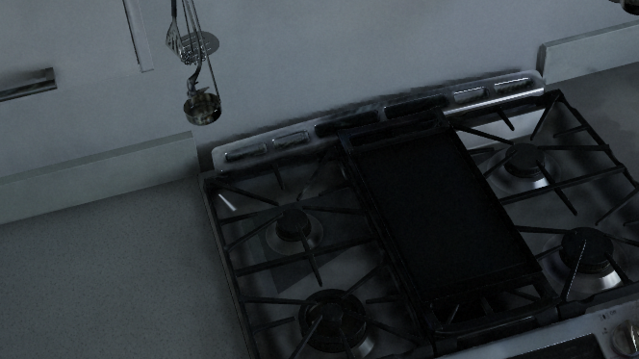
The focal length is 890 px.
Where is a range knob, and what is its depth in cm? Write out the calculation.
Location: (624, 341)
Endpoints: (625, 320), (625, 354)
Size in the image = 354 - 320 = 34 px
Real size ~ 5.4 cm
Distance from the camera = focal length * real size / size in the image = 890 * 5.4 / 34 = 141.4 cm
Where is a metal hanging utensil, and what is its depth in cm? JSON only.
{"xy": [190, 86], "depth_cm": 139.9}
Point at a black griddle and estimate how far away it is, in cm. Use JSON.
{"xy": [429, 247], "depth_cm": 155.1}
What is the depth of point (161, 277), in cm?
164.9
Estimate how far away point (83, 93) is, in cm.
167.0
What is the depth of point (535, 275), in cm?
147.5
